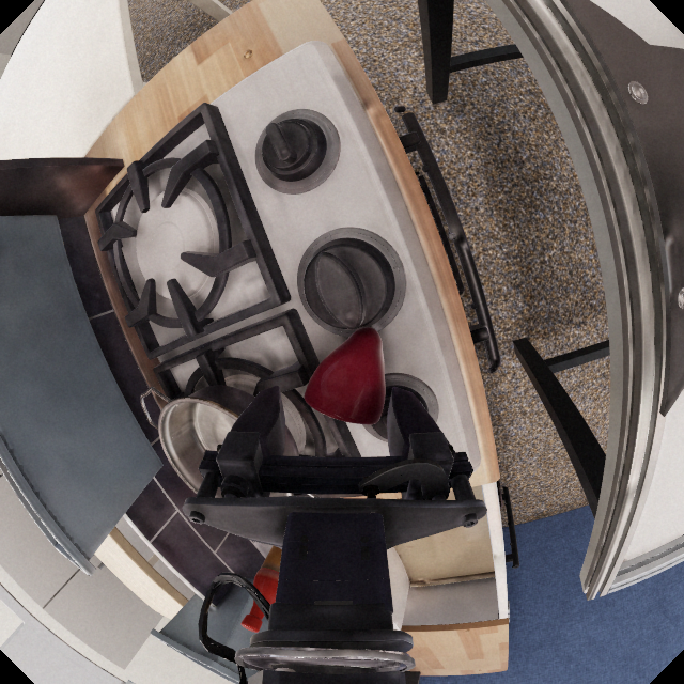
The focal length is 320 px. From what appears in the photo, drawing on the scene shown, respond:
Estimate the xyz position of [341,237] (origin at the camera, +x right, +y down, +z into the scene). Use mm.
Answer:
(0, -53, 155)

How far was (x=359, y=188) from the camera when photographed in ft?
0.48

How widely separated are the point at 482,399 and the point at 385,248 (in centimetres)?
10.7

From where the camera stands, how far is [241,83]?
0.450 feet

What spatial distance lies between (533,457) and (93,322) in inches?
38.84

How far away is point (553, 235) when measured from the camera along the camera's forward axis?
556 mm

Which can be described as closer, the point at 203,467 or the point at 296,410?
the point at 203,467

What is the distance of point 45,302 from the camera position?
0.15m

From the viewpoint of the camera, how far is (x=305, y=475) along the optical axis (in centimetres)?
10.2

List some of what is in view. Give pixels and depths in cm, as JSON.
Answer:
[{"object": "stove knob", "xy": [346, 282], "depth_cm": 14.3}, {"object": "black door handle", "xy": [473, 282], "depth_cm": 20.6}]

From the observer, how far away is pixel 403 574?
1.316 feet

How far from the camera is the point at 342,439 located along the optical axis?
0.19 m

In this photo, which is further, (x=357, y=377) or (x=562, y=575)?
(x=562, y=575)

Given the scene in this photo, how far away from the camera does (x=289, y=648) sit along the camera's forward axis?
3.8 cm

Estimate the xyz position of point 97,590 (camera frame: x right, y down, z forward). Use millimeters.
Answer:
(-909, 924, 661)

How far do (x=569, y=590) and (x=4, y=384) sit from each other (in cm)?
109.0

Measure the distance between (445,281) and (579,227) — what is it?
633 mm

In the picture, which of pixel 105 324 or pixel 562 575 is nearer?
pixel 105 324
